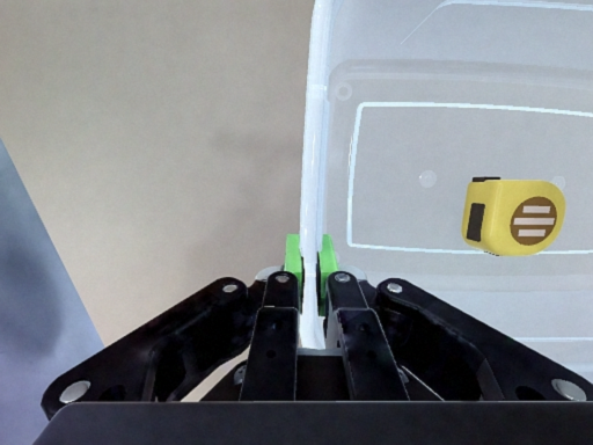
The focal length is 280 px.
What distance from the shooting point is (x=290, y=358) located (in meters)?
0.07

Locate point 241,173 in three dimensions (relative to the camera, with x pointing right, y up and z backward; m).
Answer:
(-0.044, 0.039, -0.224)

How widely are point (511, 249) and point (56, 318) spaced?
1.53 m

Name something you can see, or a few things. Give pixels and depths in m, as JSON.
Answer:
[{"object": "tape measure", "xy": [528, 216], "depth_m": 0.202}]

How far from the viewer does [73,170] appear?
0.708 ft

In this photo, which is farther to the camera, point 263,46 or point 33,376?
point 33,376

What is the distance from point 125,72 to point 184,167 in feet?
0.25

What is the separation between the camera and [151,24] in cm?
20.0

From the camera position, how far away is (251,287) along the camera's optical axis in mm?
109

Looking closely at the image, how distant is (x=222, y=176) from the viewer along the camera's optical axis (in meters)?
0.22

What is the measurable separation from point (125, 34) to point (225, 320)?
21.8 cm

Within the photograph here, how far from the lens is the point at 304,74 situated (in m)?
0.21

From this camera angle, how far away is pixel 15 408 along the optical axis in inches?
48.33

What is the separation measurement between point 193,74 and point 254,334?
0.663 feet

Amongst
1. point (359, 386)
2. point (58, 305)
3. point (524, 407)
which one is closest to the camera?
point (524, 407)

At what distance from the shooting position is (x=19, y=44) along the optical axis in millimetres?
198

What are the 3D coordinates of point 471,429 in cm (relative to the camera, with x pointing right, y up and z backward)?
(1.3, -1.5, -2.1)

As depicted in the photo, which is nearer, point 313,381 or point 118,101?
point 313,381
